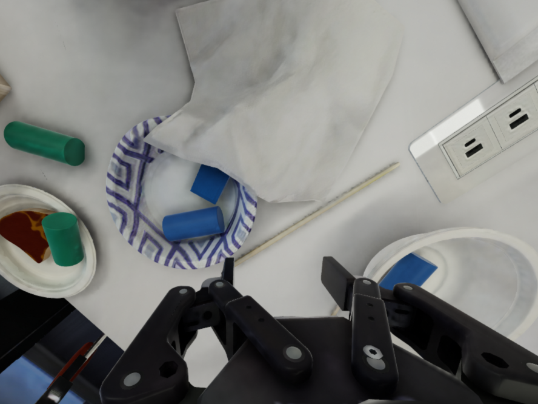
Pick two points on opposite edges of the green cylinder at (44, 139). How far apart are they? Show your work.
True span ≈ 2.8 cm
Edges: (40, 156), (48, 129)
Span in pixels = √((48 - 40)² + (156 - 129)²) = 28 px
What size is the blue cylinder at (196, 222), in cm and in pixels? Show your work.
True span ≈ 6.5 cm
Edges: (162, 229), (223, 218)
Span in pixels = √((223 - 162)² + (229 - 218)²) = 62 px
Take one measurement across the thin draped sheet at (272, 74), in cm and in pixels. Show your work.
True span ≈ 18.9 cm
Edges: (180, 29), (368, 121)
Span in pixels = √((368 - 180)² + (121 - 29)²) = 209 px
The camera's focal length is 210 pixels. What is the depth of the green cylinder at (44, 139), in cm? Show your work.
Depth = focal length · true span / span in pixels = 210 · 2.8 / 28 = 21.0 cm
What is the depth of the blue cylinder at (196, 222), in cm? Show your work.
Depth = focal length · true span / span in pixels = 210 · 6.5 / 62 = 22.0 cm
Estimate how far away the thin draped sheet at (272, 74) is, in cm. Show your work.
Depth = focal length · true span / span in pixels = 210 · 18.9 / 209 = 19.0 cm
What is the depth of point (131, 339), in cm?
32.2
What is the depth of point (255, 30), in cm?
17.6
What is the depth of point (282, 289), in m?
0.272
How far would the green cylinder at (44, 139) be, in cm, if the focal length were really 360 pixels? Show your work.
Depth = focal length · true span / span in pixels = 360 · 2.8 / 28 = 36.0 cm
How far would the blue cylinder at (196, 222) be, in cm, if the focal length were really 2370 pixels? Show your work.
Depth = focal length · true span / span in pixels = 2370 · 6.5 / 62 = 248.5 cm
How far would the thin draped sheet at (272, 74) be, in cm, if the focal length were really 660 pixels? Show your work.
Depth = focal length · true span / span in pixels = 660 · 18.9 / 209 = 59.7 cm
